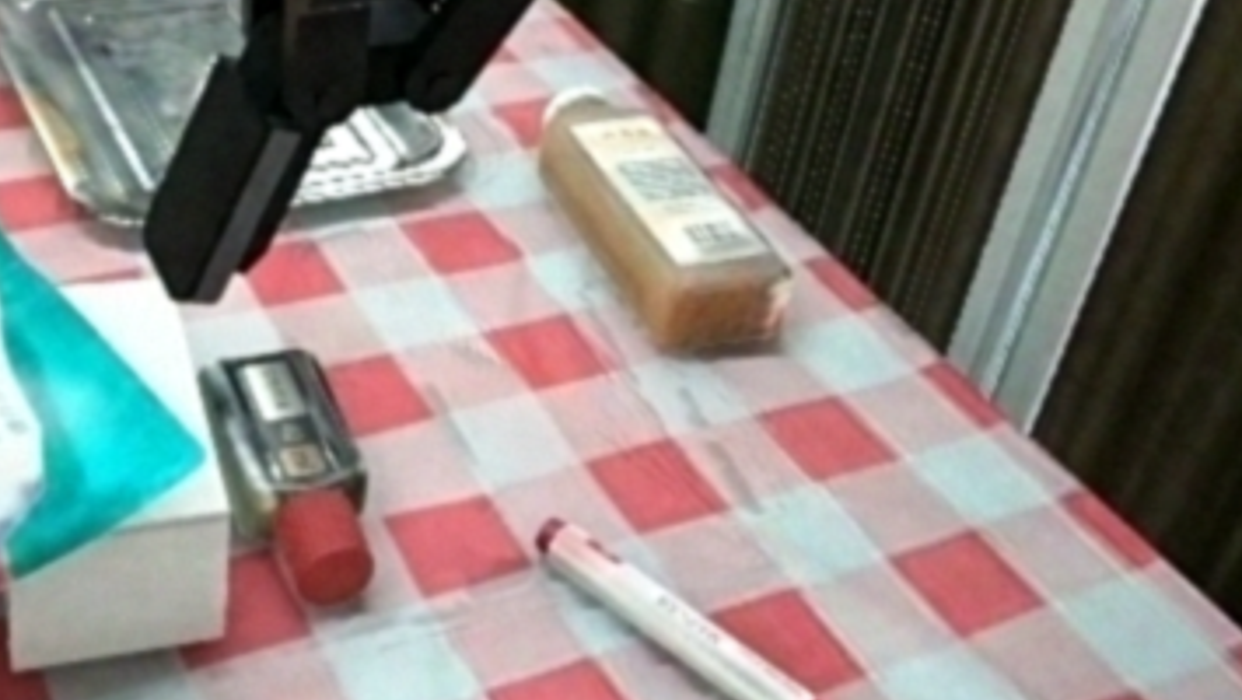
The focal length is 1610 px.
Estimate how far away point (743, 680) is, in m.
0.499
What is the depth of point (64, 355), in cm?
46.0
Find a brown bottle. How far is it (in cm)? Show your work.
Location: (718, 260)
Edges: (602, 271), (717, 185)
Span in the image = sqrt((717 - 602)^2 + (271 - 185)^2) = 144 px
Physical span ≈ 6.3 cm
Distance from the camera = focal length * physical span / span in the image = 1610 * 6.3 / 144 = 70.4 cm
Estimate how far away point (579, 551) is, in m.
0.534
